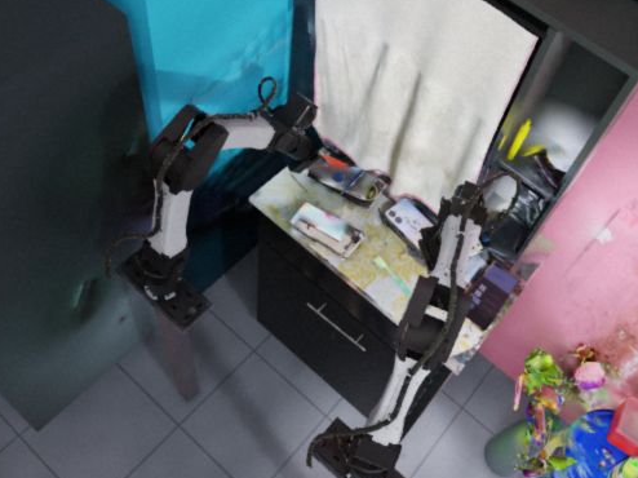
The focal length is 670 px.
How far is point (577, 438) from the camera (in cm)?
176.8
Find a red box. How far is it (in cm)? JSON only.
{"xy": [630, 448], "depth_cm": 173.7}
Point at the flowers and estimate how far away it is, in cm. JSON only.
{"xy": [535, 375], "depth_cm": 166.6}
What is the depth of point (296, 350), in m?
2.055
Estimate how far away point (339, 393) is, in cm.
203.6
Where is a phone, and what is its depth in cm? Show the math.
Position in the image: (493, 295)
Edges: (472, 284), (503, 308)
Apparent size = √((503 - 472)² + (308 - 284)²) = 39 px
Physical size ≈ 8.6 cm
Depth = focal length × physical size / apparent size = 670 × 8.6 / 39 = 147.7 cm
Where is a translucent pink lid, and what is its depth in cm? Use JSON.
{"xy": [630, 426], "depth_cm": 172.8}
